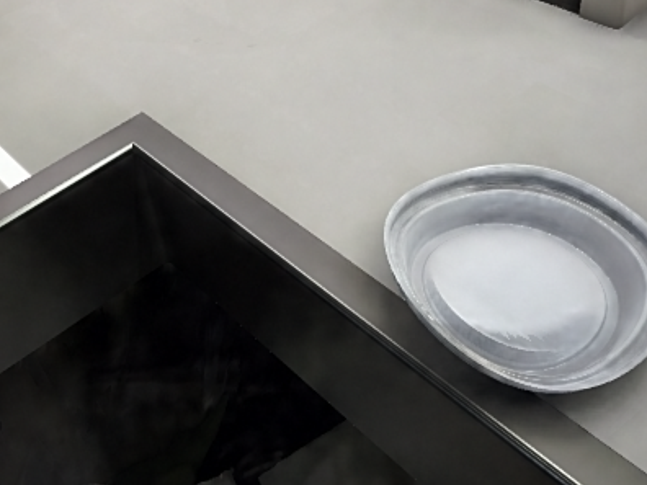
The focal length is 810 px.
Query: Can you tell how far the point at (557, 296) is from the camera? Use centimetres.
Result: From the lens, the point at (557, 296) is about 28.0 cm away.
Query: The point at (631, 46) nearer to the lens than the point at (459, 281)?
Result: no
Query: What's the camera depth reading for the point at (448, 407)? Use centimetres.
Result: Along the camera's viewing axis, the point at (448, 407) is 26.8 cm out.
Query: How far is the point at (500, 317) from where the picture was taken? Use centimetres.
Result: Looking through the camera, the point at (500, 317) is about 27.2 cm away.
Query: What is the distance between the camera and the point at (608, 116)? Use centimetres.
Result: Relative to the camera, the point at (608, 116) sits at a depth of 34.9 cm.
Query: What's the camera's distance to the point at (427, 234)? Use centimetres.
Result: Looking through the camera, the point at (427, 234) is about 29.8 cm away.
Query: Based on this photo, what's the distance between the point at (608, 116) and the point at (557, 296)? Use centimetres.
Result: distance from the point at (608, 116) to the point at (557, 296) is roughly 10.7 cm
